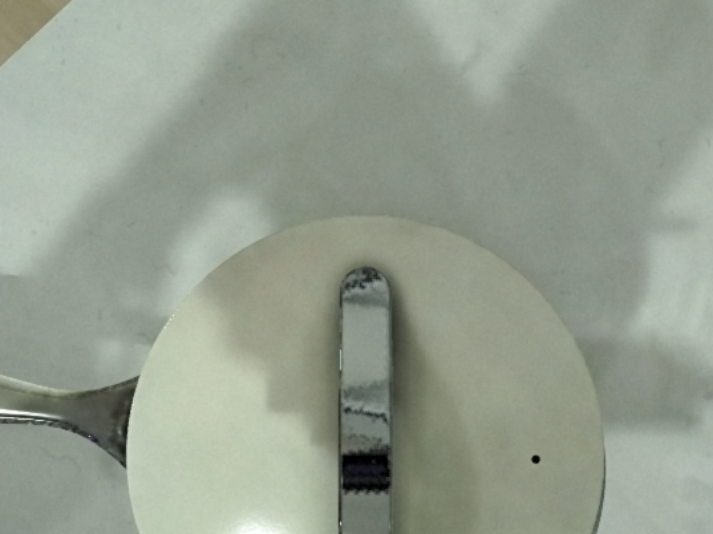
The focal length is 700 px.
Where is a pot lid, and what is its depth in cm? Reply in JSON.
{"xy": [288, 372], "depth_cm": 30.8}
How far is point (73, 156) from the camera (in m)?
0.422
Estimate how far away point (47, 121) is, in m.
0.423
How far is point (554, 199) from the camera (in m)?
0.423
